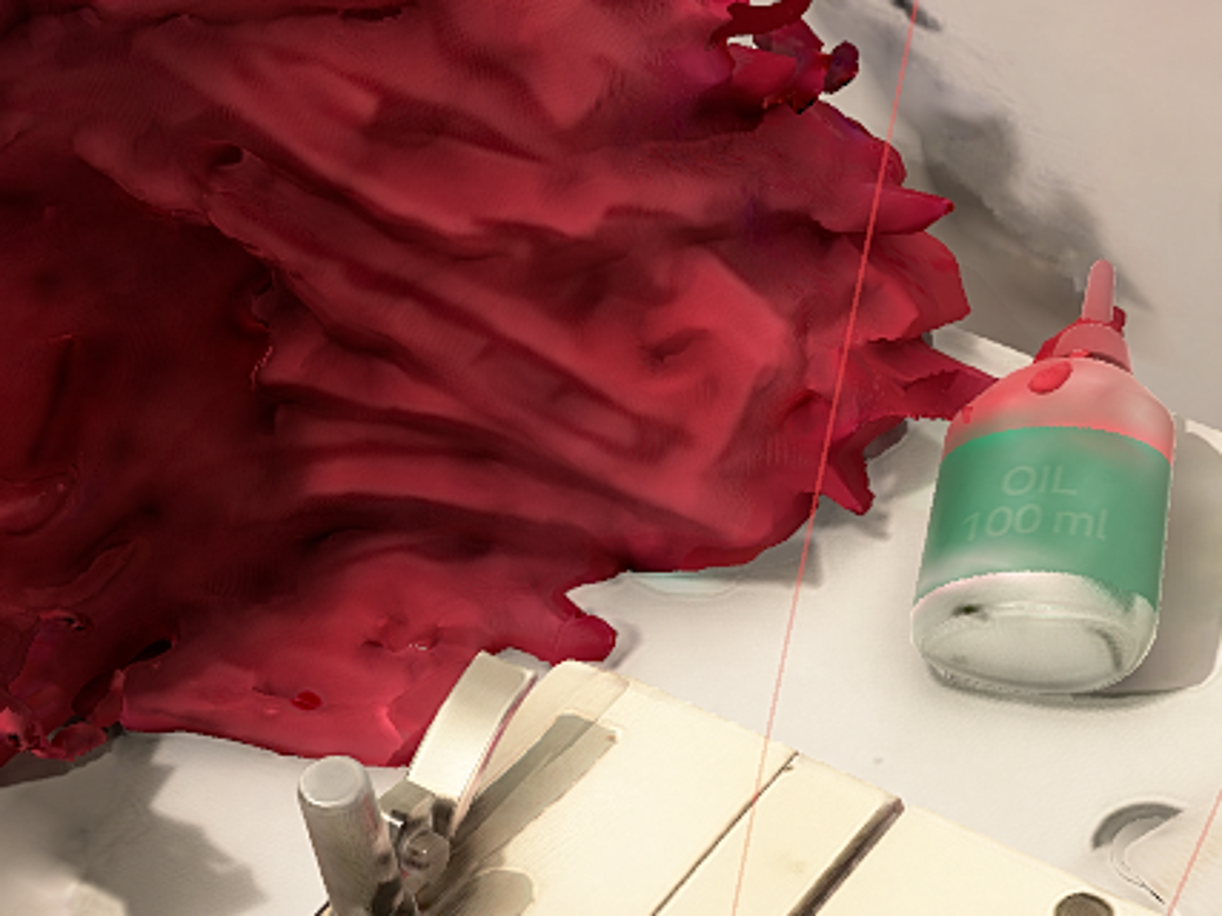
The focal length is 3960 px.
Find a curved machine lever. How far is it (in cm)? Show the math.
Position in the image: (473, 717)
Edges: (435, 794), (506, 660)
Size in the image = √((506 − 435)² + (794 − 660)²) = 152 px
True size ≈ 2.3 cm
Depth = focal length × true size ÷ size in the image = 3960 × 2.3 ÷ 152 = 59.9 cm
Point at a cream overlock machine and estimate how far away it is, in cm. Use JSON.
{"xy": [633, 888], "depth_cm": 57.7}
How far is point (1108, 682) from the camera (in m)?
0.873
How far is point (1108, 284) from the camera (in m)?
0.943
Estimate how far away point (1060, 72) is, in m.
1.043
